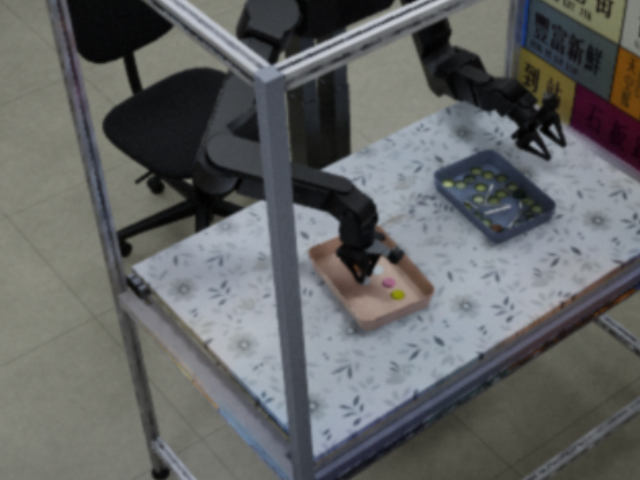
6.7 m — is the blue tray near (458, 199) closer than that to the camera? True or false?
true
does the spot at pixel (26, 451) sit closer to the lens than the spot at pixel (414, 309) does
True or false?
false
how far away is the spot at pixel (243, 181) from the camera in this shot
2.43 m or so.
